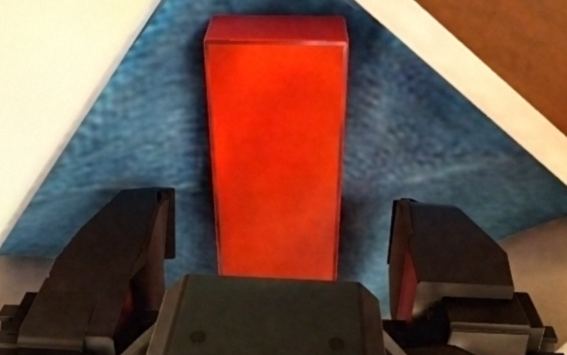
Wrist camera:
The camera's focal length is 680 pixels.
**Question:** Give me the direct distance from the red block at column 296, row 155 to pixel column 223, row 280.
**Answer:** Looks like 6 cm.

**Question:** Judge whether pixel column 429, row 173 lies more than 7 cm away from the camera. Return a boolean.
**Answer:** True

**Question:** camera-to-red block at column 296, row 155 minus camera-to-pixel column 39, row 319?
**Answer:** I'd say 3 cm.

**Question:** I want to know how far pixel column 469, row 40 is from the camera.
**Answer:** The depth is 19 cm.

